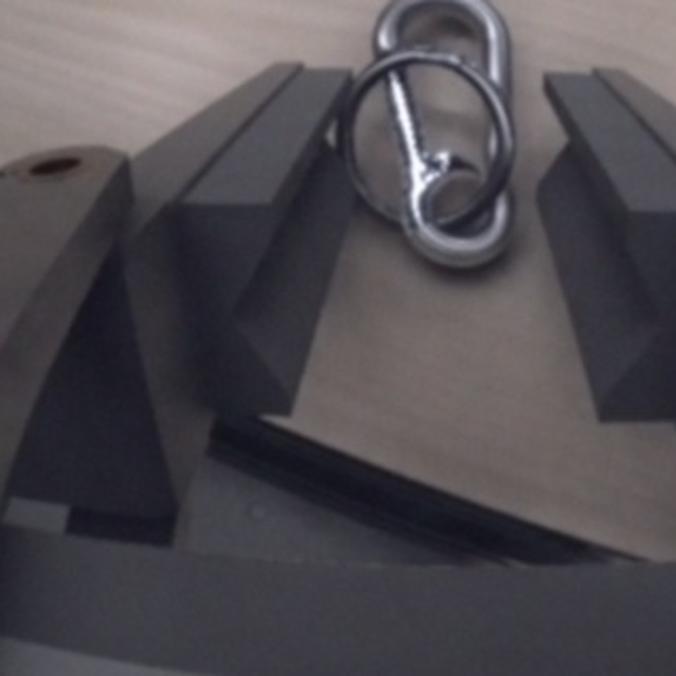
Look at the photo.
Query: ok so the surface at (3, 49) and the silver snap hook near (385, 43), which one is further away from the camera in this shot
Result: surface at (3, 49)
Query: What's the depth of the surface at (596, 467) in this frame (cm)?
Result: 10.9
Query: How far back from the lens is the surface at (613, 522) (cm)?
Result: 10.7
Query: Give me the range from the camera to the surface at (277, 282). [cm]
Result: 7.4
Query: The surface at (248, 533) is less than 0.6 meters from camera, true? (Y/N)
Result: Y
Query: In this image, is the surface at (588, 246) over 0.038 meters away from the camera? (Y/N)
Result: Y
